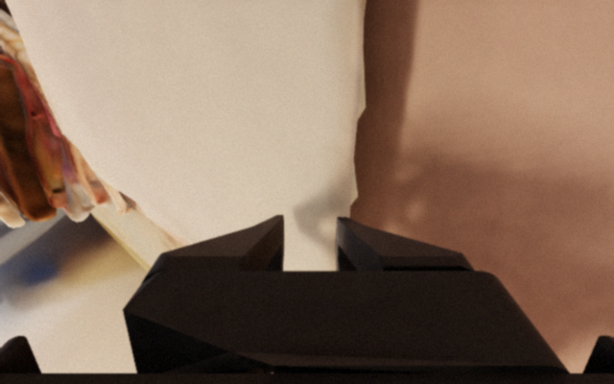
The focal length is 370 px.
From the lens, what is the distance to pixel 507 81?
0.342 ft

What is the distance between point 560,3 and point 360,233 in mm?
74

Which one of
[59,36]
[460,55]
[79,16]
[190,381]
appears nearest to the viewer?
[190,381]

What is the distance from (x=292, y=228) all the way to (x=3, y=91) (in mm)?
338

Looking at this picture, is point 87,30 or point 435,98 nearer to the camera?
point 435,98

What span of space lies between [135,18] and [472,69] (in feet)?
0.395

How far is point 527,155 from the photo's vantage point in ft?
0.372

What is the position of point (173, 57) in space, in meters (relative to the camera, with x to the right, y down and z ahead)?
(-0.050, -0.051, 0.138)

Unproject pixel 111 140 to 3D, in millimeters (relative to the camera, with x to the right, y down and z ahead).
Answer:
(-121, -32, 226)

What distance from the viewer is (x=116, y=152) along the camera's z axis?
0.234 m

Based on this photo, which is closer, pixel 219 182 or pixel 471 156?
pixel 471 156

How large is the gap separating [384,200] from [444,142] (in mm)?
47

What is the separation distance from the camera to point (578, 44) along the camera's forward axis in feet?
0.292

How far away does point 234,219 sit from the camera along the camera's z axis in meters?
0.189

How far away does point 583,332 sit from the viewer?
0.139 m

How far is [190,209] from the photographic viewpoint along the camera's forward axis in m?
0.217

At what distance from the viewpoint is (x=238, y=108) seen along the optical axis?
0.135 meters
